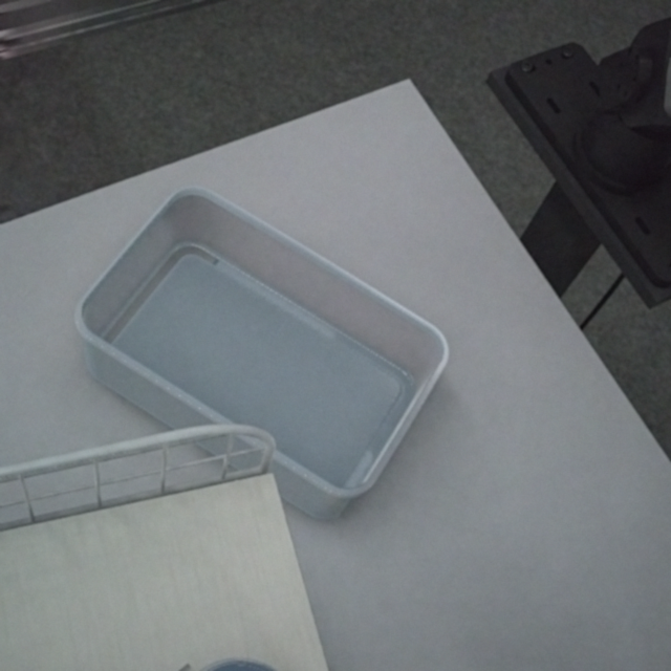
(1) Which is nearer in depth, the spot at (275, 101) or the clear plastic food container near (326, 341)?
Solution: The clear plastic food container near (326, 341) is nearer the lens.
(2) Let me know whether the spot at (62, 589) is farther from the camera than 50 centimetres. Return a boolean.
Solution: false
(3) Please verify whether the lens is less than 100 centimetres from the spot at (483, 147). Return a boolean.
Solution: false
